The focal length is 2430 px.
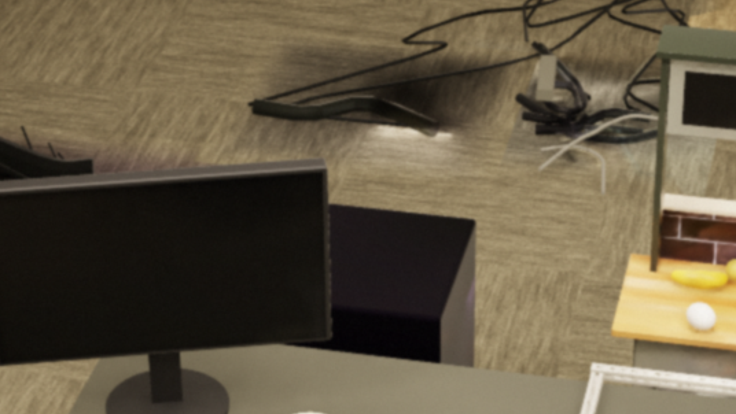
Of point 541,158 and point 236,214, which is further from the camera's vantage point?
point 541,158

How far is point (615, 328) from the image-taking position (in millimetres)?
4049

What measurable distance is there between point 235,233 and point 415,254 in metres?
0.668

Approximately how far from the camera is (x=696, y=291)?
4143 millimetres

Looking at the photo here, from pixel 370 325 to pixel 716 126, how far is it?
685 mm

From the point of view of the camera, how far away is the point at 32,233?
145.04 inches

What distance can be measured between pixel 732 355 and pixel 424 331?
52.6 centimetres

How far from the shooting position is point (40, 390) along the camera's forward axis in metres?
4.883

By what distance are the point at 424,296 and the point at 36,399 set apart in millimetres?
1023

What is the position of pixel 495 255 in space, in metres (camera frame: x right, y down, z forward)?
(0.277, 0.106, 5.297)

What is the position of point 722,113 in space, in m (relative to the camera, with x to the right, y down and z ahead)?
(0.585, -0.155, 4.011)

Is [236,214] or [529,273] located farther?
[529,273]

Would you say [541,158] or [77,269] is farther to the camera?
[541,158]

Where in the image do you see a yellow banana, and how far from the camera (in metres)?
[696, 283], 4.131 metres

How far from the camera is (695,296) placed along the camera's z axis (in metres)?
4.128

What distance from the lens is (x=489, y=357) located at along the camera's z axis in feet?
16.289

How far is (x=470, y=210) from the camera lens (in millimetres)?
5462

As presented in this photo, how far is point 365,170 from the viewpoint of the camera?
18.431 ft
